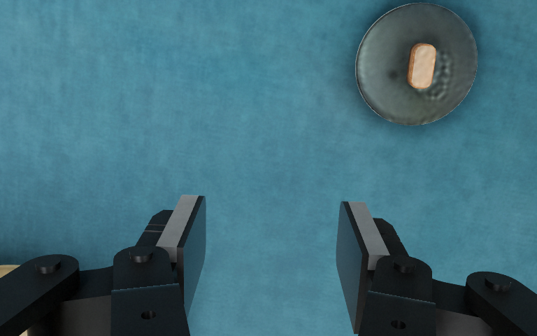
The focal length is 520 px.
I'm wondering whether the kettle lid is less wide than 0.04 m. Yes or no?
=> no
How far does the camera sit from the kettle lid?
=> 0.261 m or so.
